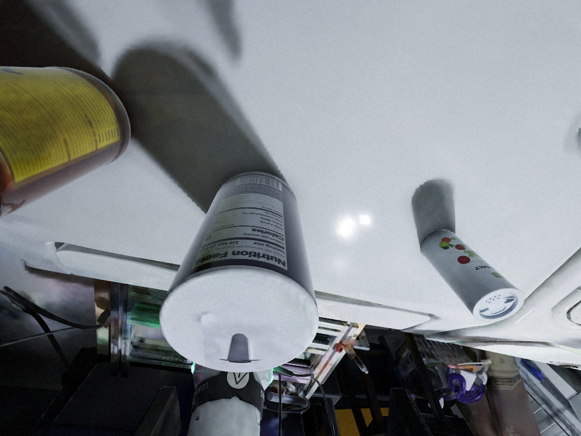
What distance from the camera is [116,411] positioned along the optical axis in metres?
0.539

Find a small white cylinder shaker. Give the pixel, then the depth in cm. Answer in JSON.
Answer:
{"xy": [495, 306], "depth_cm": 21.3}

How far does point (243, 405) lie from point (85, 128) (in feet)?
1.371

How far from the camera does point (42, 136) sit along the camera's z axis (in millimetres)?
125

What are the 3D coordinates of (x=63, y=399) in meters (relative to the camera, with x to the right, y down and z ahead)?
(-0.519, 0.416, 0.572)

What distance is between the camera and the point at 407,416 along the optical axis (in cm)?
8.7

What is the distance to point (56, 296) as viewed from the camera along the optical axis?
147.3cm

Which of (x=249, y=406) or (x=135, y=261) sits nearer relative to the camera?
(x=135, y=261)

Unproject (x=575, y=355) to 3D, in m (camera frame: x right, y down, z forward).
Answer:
(0.517, 0.250, 0.453)

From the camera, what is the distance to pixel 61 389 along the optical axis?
588 mm

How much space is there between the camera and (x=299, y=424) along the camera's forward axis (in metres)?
0.647

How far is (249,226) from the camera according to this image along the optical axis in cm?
14.8

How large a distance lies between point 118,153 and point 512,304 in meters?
0.348

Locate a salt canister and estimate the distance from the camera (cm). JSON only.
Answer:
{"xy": [231, 313], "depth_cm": 13.0}

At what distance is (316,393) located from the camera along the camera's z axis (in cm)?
70.8

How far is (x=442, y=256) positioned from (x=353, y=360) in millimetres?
1684

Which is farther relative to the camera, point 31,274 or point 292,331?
point 31,274

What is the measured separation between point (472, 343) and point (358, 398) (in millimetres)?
1406

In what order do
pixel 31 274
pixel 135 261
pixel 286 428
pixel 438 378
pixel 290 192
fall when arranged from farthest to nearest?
pixel 438 378 > pixel 31 274 > pixel 286 428 > pixel 135 261 > pixel 290 192
